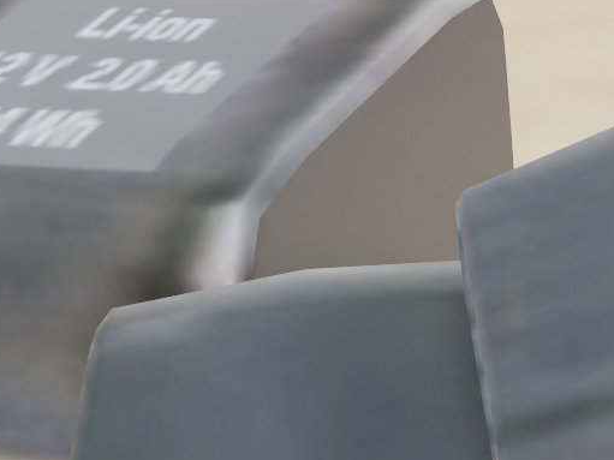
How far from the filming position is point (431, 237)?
467mm

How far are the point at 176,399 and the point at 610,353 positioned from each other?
1.97 inches

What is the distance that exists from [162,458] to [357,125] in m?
0.101

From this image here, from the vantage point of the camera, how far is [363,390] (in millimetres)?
355

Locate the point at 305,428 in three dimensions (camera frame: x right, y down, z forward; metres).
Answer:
(0.000, 0.018, 0.349)

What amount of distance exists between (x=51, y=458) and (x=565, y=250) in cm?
10.4

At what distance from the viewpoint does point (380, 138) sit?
449mm

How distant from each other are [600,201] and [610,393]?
1.40 inches

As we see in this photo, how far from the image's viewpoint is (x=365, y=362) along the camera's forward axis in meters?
0.361

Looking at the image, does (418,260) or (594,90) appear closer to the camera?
(418,260)

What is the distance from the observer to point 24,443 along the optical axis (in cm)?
43.4

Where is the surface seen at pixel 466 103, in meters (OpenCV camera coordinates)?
(0.020, -0.015, 0.475)

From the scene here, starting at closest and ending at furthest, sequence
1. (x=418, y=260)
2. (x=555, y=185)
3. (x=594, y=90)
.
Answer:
(x=555, y=185), (x=418, y=260), (x=594, y=90)

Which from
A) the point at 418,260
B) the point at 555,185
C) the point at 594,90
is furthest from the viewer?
the point at 594,90

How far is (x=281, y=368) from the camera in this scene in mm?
361

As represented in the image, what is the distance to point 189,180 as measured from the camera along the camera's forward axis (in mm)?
424

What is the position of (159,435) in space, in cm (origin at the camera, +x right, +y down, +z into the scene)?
(-1.3, 1.9, 35.3)

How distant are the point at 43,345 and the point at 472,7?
0.259ft

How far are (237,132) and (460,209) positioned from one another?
0.071 m

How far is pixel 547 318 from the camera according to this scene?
0.337 m

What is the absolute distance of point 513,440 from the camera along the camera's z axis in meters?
0.322
